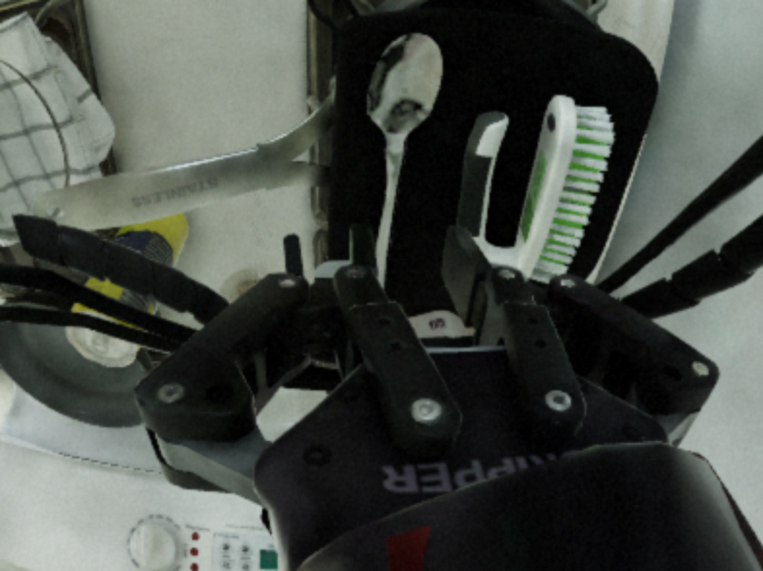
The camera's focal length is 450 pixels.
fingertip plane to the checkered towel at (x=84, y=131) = 131 millimeters
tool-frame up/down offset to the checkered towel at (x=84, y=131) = 29 millimeters up
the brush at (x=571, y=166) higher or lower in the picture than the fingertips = higher
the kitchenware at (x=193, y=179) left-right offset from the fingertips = 95 millimeters to the left
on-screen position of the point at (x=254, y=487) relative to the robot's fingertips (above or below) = below
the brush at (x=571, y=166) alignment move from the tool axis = 87 millimeters to the right, then 27 millimeters up
